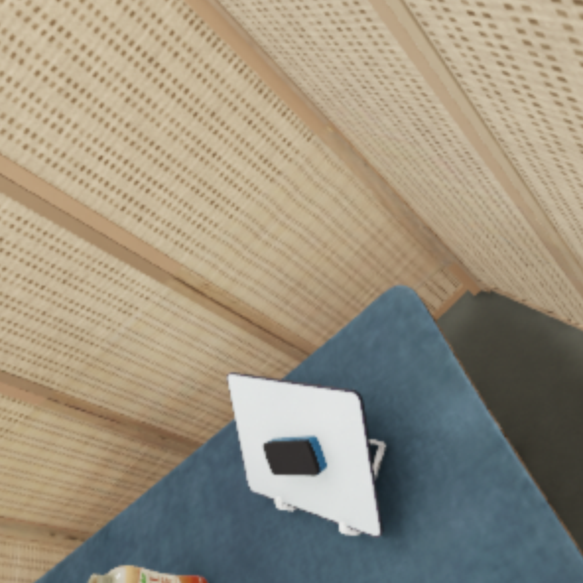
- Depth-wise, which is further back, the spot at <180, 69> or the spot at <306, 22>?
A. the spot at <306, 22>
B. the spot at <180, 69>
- B.
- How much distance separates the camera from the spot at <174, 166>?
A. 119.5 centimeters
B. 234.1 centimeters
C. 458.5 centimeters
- A.
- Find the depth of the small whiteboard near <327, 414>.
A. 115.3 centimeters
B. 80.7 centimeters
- B.
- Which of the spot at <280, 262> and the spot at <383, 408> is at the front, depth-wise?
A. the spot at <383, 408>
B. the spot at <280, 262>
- A.
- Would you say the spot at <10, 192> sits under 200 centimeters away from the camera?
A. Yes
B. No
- A.
